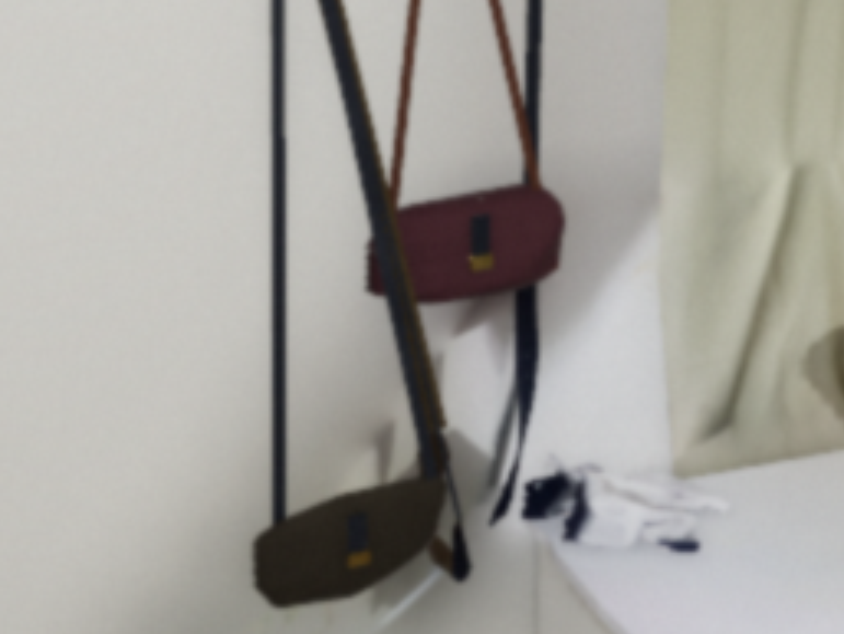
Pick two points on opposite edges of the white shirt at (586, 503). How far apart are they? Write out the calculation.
Real size ~ 22.0 cm
Opposite edges: (522, 492), (696, 523)
Size in the image = sqrt((696 - 522)**2 + (523 - 492)**2) = 177 px
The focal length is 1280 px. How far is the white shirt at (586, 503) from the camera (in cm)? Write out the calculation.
Distance = focal length * real size / size in the image = 1280 * 22.0 / 177 = 159.1 cm
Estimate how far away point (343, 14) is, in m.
1.437
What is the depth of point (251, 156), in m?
1.498
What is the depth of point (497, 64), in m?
1.555
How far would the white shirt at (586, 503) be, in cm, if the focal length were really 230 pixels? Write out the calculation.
Distance = focal length * real size / size in the image = 230 * 22.0 / 177 = 28.6 cm
